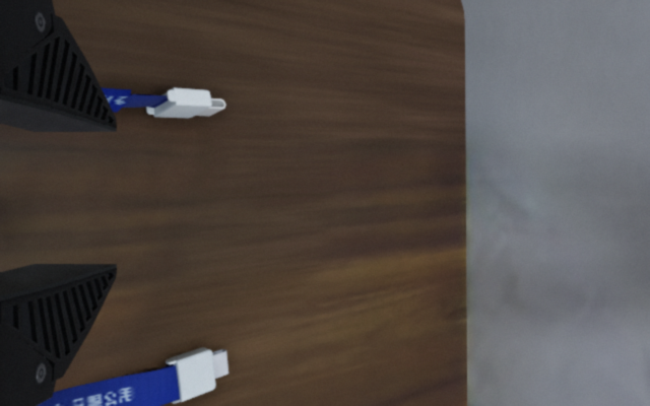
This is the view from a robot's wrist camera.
Q1. Does the spot at pixel <17, 1> appear closer to the camera than the white clip seen at <187, 105> in this picture? Answer in JSON.
A1. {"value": true}

Q2. Does the spot at pixel <168, 26> appear closer to the camera than the spot at pixel <299, 4> in this picture? Answer in JSON.
A2. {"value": true}

Q3. Does the spot at pixel <205, 281> appear closer to the camera than the spot at pixel <329, 216> in this picture? Answer in JSON.
A3. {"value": true}

